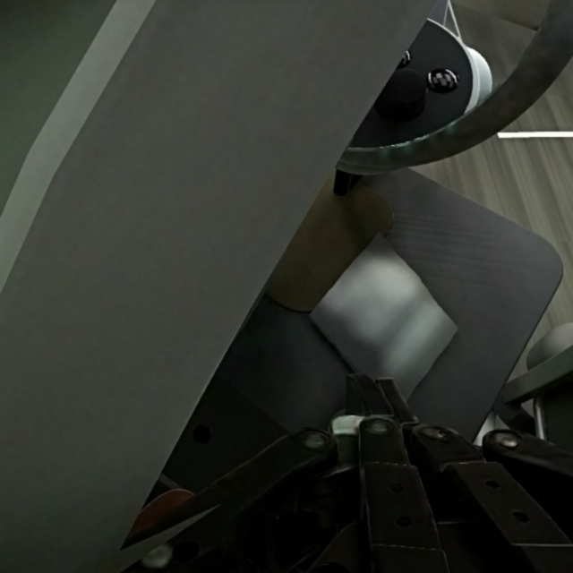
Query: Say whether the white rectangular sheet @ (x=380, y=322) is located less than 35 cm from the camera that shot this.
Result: yes
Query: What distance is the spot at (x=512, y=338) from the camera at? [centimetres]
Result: 19 cm from the camera.
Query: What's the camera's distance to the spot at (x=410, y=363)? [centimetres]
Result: The depth is 18 cm.
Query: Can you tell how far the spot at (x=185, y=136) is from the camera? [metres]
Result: Looks like 0.03 m.
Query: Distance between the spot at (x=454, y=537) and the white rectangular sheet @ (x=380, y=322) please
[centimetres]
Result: Estimated: 11 cm.
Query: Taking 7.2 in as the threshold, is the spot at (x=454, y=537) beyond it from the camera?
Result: no
